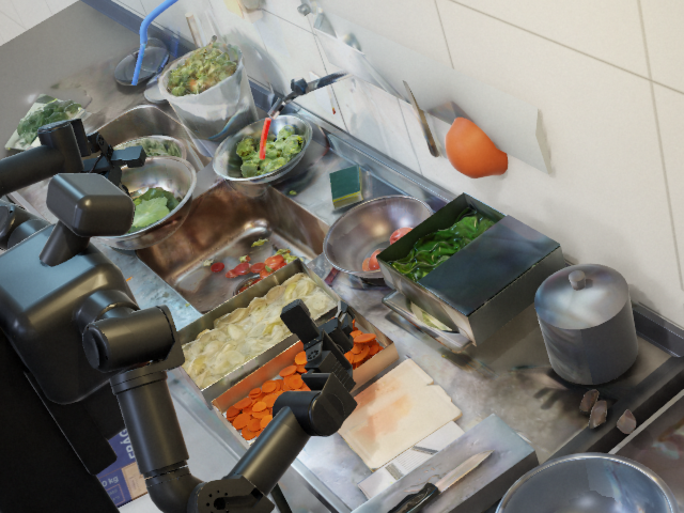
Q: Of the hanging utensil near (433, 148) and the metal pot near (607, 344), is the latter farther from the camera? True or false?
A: false
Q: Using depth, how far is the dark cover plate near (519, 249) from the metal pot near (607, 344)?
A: approx. 29 centimetres
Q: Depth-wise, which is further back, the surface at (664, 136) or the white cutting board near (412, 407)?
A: the white cutting board near (412, 407)
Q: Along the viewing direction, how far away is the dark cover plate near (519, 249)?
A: approx. 245 centimetres
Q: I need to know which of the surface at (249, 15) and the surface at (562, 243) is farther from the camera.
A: the surface at (249, 15)
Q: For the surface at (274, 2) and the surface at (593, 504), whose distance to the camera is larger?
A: the surface at (274, 2)
